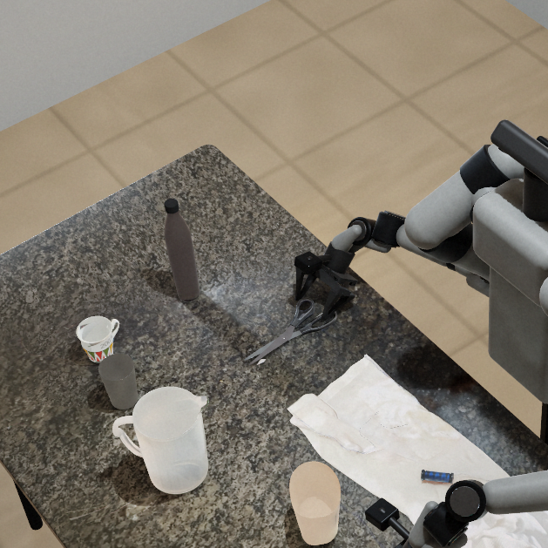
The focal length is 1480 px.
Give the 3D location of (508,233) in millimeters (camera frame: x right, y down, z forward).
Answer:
(377, -66, 2384)

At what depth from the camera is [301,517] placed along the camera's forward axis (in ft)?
8.503

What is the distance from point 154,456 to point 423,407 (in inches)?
21.12

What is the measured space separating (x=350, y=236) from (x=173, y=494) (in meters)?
0.622

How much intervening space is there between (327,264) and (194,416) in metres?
0.454

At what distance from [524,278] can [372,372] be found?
1.929 ft

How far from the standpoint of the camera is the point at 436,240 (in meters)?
2.546

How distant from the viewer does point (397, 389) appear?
2.883 m

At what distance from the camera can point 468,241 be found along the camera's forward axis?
2579mm

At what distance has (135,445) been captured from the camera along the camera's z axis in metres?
2.749

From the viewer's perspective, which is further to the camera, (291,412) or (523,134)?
(291,412)

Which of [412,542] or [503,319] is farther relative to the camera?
[503,319]

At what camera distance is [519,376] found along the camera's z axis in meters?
2.650

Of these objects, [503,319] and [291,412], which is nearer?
[503,319]

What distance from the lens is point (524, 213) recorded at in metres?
2.390

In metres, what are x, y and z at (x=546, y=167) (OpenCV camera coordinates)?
(0.419, -0.163, 2.272)

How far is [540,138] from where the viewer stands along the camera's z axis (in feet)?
7.614
